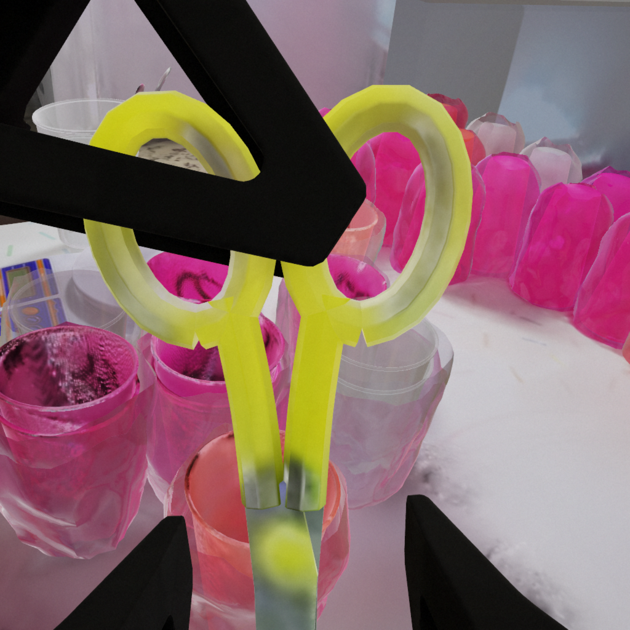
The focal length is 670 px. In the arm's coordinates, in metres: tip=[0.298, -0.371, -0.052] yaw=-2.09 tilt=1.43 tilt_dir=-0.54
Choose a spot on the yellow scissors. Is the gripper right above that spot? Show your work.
Yellow scissors: at (222, 321)
Spot straight below the gripper: (294, 548)
Offset right in the picture ≈ -0.015 m
Offset up in the picture ≈ 0.016 m
Picture right, in the arm's axes = (cos(yaw), sin(yaw)) = (cos(-2.09), sin(-2.09)) = (-0.496, -0.868)
Picture up, in the arm's axes = (-sin(yaw), cos(yaw)) = (0.868, -0.496)
Move = offset right × picture right + offset up × picture up = -0.015 × (-0.496, -0.868) + 0.016 × (0.868, -0.496) = (0.021, 0.005) m
New position = tip + move = (0.298, -0.371) + (0.021, 0.005) = (0.319, -0.366) m
Length of the move = √(0.021² + 0.005²) = 0.022 m
Lined up (within 0.02 m)? 0.022 ≥ 0.02, so no
